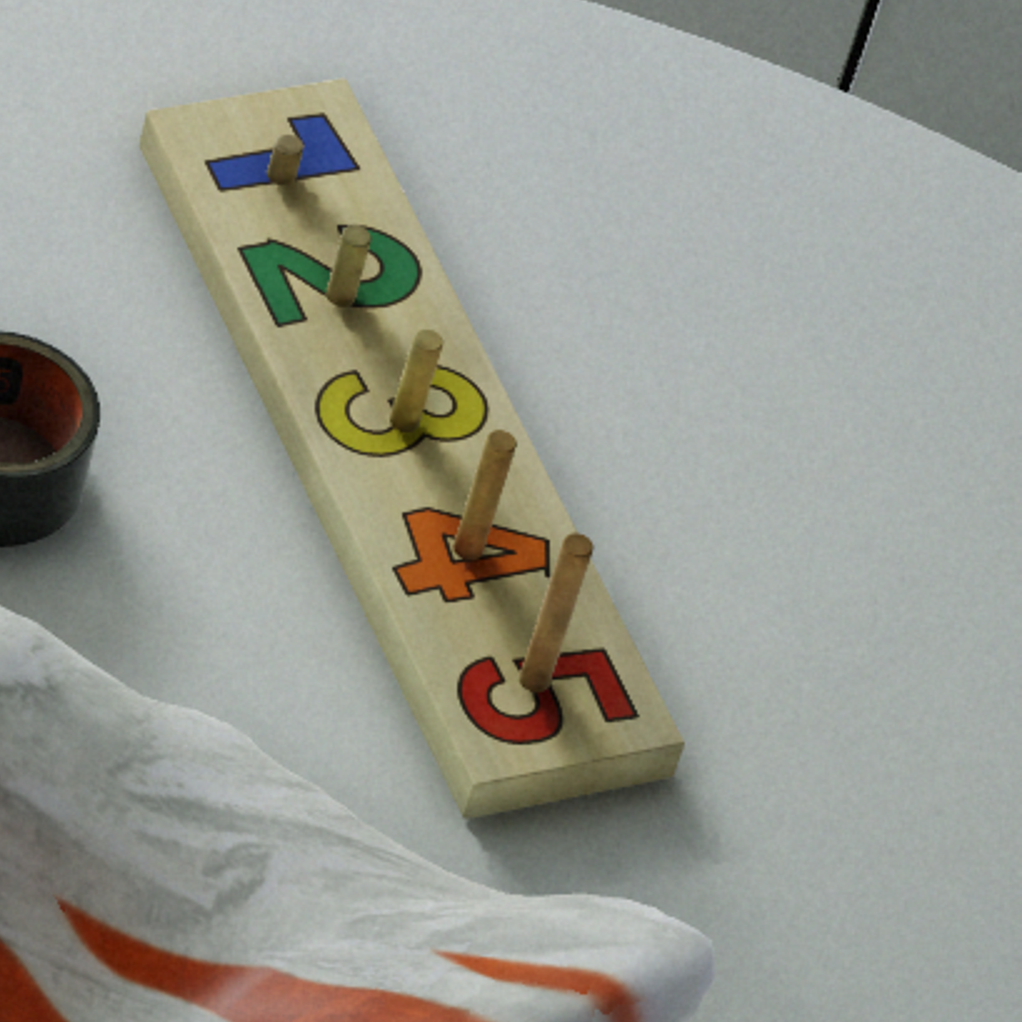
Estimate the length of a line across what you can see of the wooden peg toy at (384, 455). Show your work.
Real size ≈ 5.6 cm
Edges: (307, 493), (507, 397)
Size in the image = √((507 − 307)² + (493 − 397)²) = 222 px
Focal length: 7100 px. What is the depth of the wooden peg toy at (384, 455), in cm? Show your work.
Depth = focal length × real size / size in the image = 7100 × 5.6 / 222 = 179.1 cm
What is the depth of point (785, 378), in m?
1.75
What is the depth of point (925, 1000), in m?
1.63
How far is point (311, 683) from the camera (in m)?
1.66
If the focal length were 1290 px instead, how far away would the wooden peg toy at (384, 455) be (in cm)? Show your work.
Depth = focal length × real size / size in the image = 1290 × 5.6 / 222 = 32.5 cm
